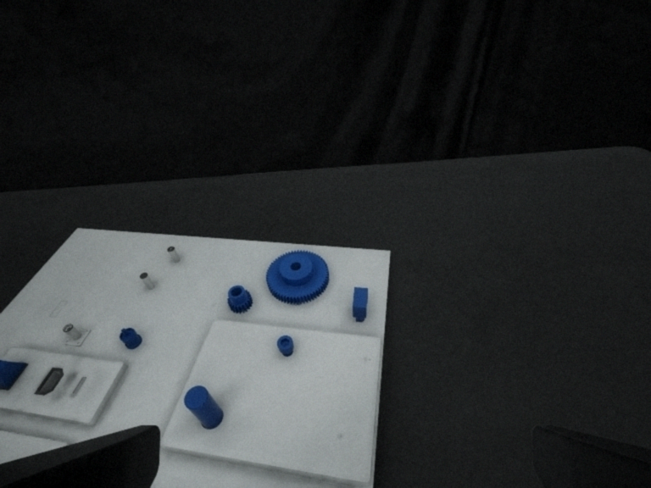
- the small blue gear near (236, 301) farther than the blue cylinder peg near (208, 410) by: 0.091 metres
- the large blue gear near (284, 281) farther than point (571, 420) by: 0.088 metres
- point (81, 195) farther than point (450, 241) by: 0.116 metres
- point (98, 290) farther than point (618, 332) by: 0.070 metres
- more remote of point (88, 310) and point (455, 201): point (455, 201)
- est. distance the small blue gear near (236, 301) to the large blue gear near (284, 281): 0.049 metres
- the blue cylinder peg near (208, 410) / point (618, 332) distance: 0.339 metres
